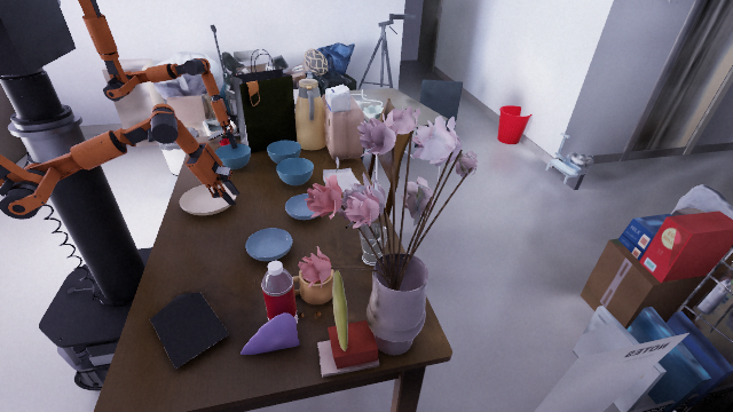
The camera is separated from pixel (259, 90) by 1.510 meters.
The 3D distance between the black flat case at (196, 325) and pixel (266, 327) comes to 0.204 meters.
The photo places the blue dish at (275, 245) at a depth of 1.129 meters.
As the crow flies, the white booklet at (323, 349) to the blue bowl at (299, 169) is 0.820 meters.
distance from the yellow thermos jug at (306, 110) to the blue dish at (275, 245) is roughly 0.691 meters
Of the blue bowl at (299, 169) and the black flat case at (196, 325), the lower depth value goes to the black flat case.
From where the picture was taken, the yellow thermos jug at (306, 110) is about 1.568 meters away.
